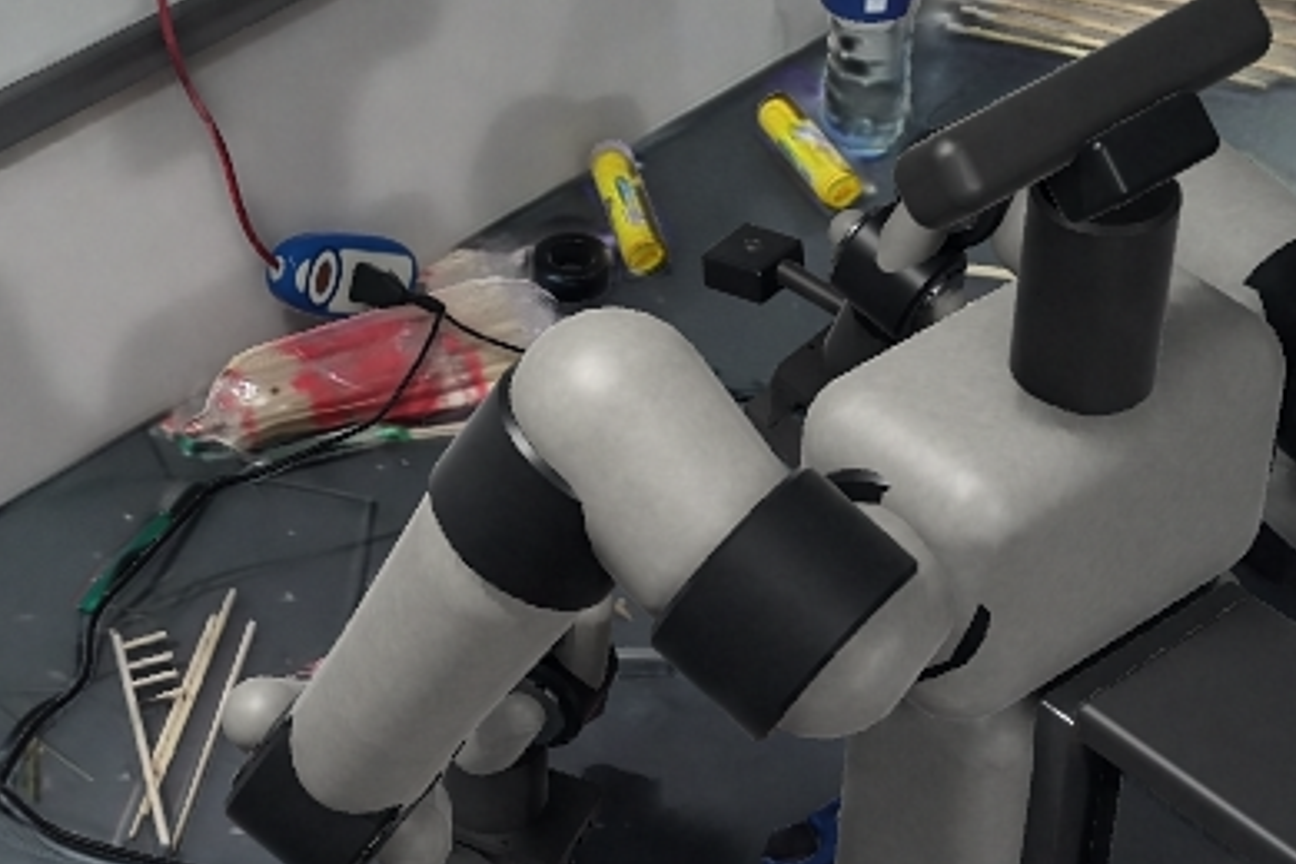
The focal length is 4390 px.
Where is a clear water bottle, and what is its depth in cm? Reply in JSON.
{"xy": [882, 14], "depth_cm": 281.8}
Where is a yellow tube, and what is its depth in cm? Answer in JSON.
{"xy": [802, 147], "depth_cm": 286.2}
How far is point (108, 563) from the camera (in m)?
2.579
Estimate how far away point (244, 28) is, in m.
2.583
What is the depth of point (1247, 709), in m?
1.781
